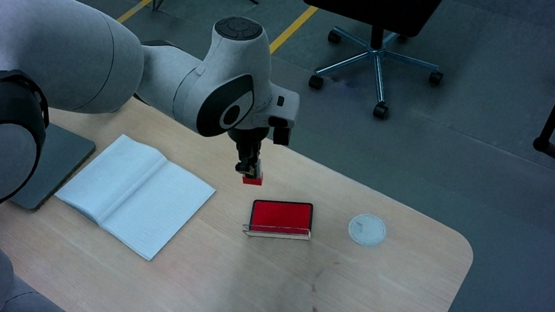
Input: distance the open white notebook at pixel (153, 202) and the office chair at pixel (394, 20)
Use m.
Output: My estimate is 1.13 meters.
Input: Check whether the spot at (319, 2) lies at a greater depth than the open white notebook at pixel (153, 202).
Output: yes
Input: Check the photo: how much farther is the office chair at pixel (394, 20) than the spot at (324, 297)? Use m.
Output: Around 0.86 meters, I think.
